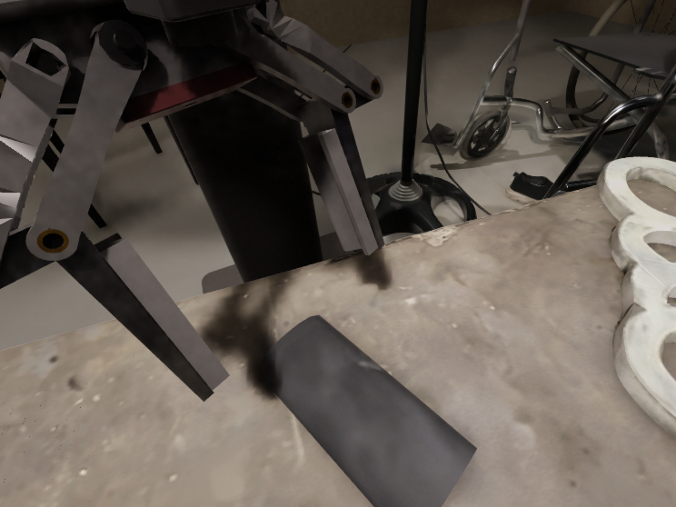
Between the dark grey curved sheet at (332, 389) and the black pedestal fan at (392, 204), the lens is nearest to the dark grey curved sheet.
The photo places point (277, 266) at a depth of 62.1cm.
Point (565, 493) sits 15.0cm from the camera.
